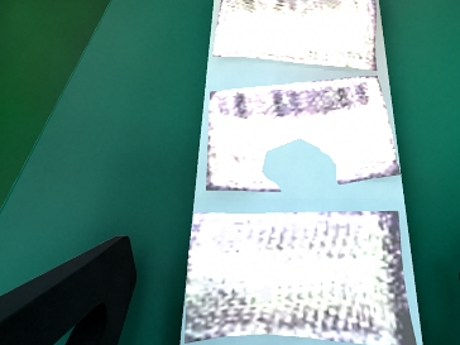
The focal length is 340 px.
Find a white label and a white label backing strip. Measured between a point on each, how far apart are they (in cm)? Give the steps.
White label: pixel (345, 292), depth ≈ 9.0 cm
White label backing strip: pixel (310, 182), depth ≈ 10.3 cm
Difference in the image plane ≈ 2.8 cm
Depth difference = 10.3 − 9.0 = 1.3 cm
Total distance = √(difference in the image plane² + depth difference²) = √(2.8² + 1.3²) = 3.1 cm
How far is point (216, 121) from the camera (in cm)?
10.7
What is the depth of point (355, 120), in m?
0.108
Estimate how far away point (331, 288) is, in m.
0.090
